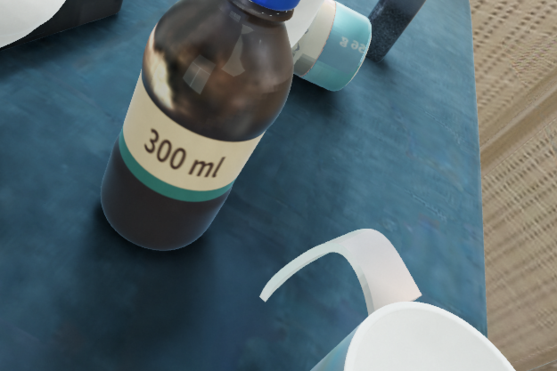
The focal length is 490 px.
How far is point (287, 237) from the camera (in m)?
0.301
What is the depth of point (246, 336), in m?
0.247
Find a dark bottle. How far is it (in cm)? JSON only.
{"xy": [204, 65], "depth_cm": 17.2}
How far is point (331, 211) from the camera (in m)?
0.334
